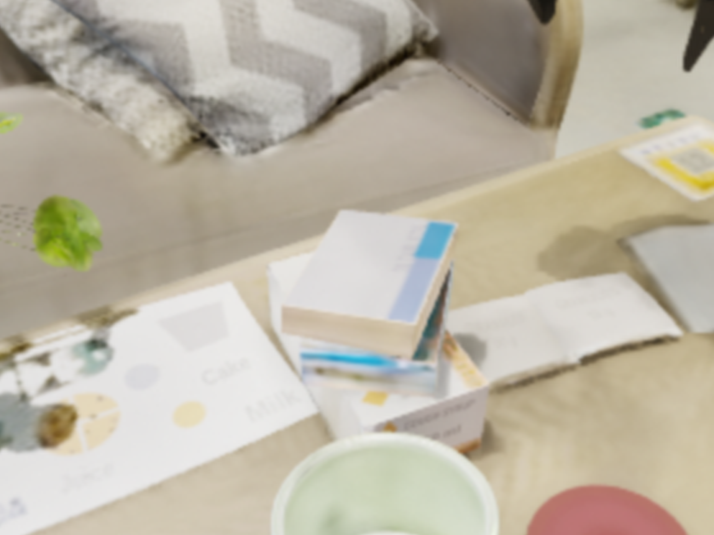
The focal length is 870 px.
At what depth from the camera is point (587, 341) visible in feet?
1.871

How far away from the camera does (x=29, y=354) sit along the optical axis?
0.587 meters

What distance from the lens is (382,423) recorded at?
1.511 feet

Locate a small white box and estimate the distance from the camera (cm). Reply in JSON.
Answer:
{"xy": [403, 280], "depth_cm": 47.3}

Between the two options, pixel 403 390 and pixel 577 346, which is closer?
pixel 403 390

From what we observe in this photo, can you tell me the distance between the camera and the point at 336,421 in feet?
1.650

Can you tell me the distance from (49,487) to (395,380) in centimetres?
20.9

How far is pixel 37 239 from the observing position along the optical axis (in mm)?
535

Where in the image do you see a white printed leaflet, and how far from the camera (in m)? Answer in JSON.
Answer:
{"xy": [65, 395], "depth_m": 0.554}

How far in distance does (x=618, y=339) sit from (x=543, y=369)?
0.194ft

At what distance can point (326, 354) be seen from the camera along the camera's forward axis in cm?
46.4

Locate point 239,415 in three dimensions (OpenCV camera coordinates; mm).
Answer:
(-72, 93, 535)

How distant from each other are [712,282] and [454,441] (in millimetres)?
251

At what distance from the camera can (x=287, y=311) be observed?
0.463 metres

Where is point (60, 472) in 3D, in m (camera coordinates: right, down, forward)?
(-0.172, 0.120, 0.503)

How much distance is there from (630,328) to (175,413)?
30.5 centimetres

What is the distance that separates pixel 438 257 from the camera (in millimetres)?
487

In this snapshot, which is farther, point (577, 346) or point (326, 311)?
point (577, 346)
